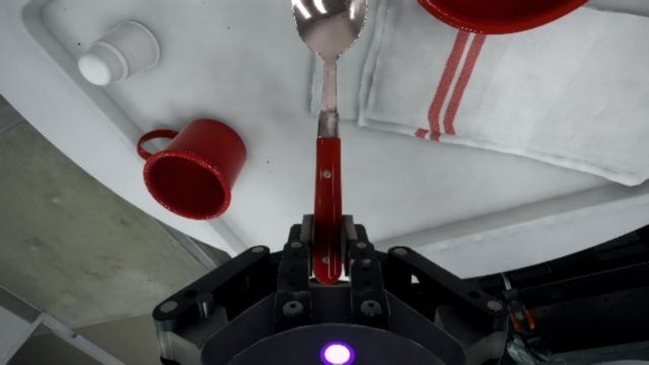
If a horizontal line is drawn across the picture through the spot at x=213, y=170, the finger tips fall below it.
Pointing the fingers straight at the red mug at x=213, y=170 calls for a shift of 11 centimeters left and 0 centimeters up.
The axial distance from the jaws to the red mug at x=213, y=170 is 13 centimeters.
